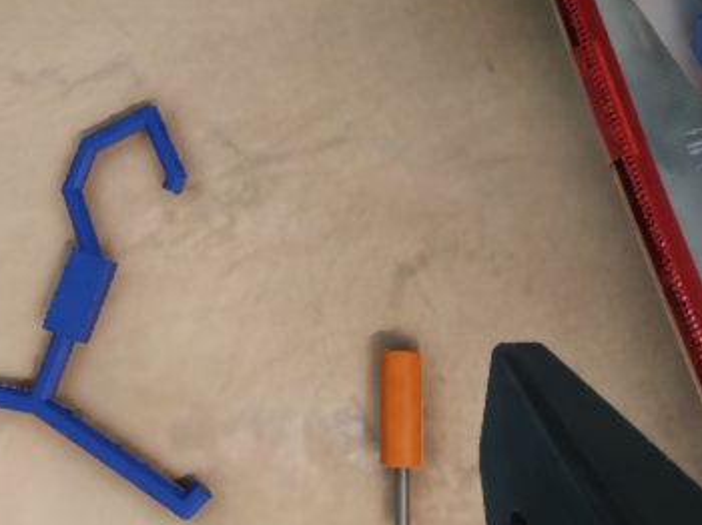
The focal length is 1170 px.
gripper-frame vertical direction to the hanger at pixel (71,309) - down
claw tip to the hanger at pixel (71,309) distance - 345mm
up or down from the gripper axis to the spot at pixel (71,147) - down
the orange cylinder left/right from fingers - 57mm to the right
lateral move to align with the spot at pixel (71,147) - 63mm to the left
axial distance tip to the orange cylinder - 213mm
